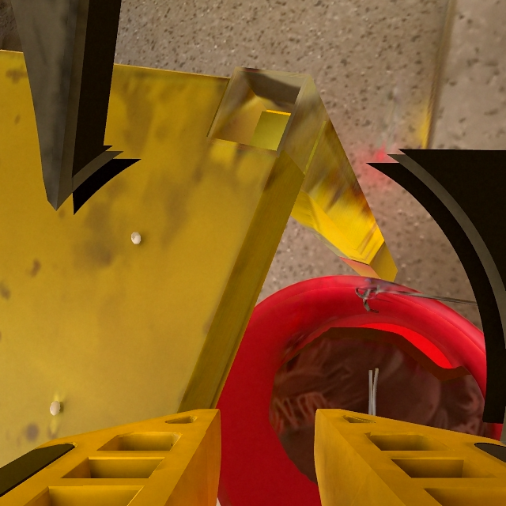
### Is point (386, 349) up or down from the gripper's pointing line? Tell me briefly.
It's down.

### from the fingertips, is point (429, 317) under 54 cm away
Yes

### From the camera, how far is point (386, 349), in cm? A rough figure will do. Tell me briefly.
The camera is separated from point (386, 349) by 45 cm.

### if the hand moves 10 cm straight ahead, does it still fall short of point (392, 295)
Yes

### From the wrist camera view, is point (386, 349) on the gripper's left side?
No

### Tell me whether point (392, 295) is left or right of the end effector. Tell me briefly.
Point (392, 295) lies to the gripper's right.

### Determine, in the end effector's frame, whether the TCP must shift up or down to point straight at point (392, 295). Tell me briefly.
It's down.

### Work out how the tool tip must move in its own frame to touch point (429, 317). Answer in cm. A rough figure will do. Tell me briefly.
Go 15 cm right, 8 cm down and 26 cm forward.

